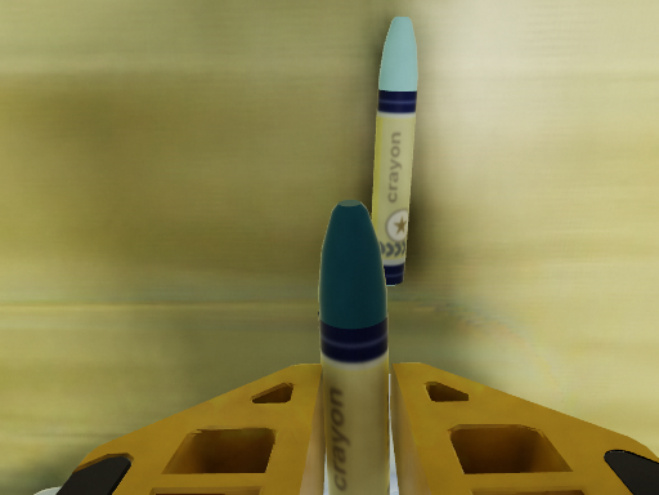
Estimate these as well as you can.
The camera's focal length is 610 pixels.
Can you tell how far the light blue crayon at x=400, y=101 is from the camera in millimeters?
about 156 millimetres
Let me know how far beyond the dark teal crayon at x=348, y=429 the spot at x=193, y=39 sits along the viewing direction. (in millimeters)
about 71 millimetres
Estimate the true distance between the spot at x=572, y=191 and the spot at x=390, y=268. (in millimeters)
about 56 millimetres
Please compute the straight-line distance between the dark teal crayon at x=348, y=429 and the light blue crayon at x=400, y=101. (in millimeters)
about 93 millimetres
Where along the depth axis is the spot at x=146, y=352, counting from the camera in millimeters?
about 197 millimetres
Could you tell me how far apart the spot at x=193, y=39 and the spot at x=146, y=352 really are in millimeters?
about 99 millimetres
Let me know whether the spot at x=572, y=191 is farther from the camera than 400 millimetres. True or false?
false
